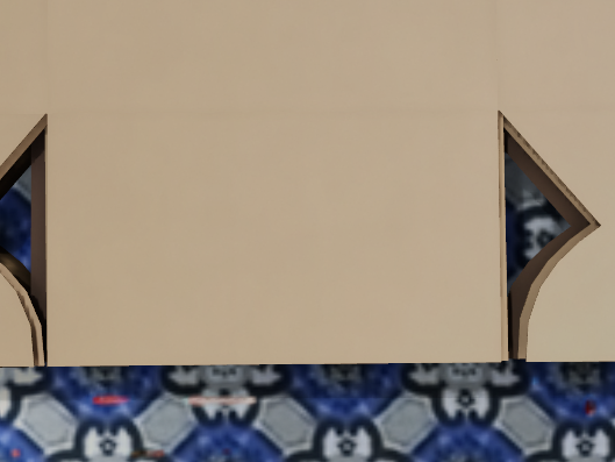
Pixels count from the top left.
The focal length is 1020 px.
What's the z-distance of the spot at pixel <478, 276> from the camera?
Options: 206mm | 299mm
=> 299mm
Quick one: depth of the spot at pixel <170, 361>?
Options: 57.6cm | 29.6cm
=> 29.6cm
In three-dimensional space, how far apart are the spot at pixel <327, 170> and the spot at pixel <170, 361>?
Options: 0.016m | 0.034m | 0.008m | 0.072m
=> 0.072m
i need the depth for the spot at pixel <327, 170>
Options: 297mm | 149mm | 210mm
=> 297mm
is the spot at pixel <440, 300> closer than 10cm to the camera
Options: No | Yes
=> No
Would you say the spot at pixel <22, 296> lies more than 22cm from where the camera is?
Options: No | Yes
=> Yes
